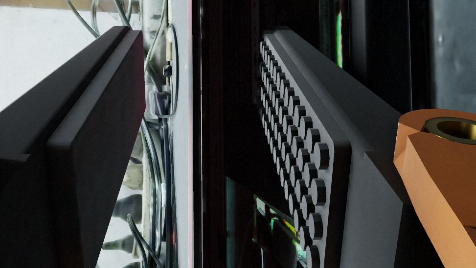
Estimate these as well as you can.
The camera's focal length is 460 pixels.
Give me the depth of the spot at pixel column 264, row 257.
17.0 centimeters
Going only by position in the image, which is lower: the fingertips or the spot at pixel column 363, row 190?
the spot at pixel column 363, row 190
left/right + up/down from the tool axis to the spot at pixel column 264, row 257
right: 2.3 centimeters / down: 8.2 centimeters
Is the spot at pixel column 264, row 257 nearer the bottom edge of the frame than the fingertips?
yes
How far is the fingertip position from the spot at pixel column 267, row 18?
6.2 centimeters
